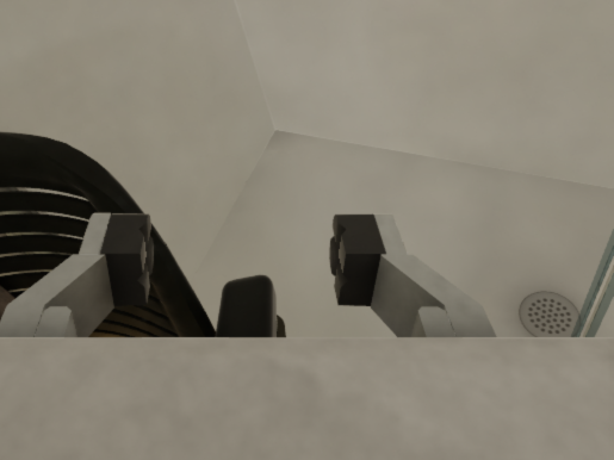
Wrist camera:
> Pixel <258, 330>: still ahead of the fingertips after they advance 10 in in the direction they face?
No.
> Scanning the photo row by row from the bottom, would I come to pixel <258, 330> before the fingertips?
Yes.
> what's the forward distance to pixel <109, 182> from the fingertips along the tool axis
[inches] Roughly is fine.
Approx. 10 in.
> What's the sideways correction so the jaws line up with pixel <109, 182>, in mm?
Best guess: 100 mm left.
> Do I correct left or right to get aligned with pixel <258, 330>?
It's right for pixel <258, 330>.
